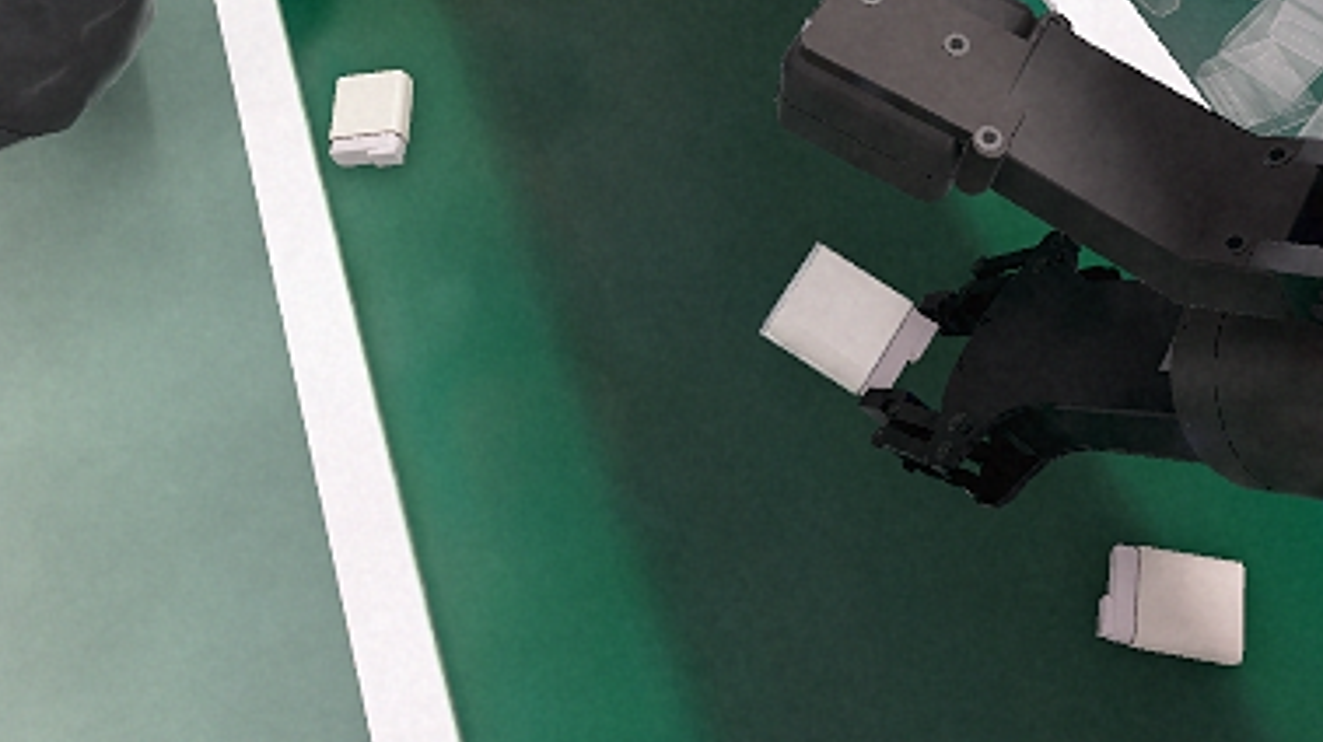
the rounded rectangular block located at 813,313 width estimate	43 millimetres
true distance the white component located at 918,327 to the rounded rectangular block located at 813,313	40 millimetres
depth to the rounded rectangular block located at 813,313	374 millimetres
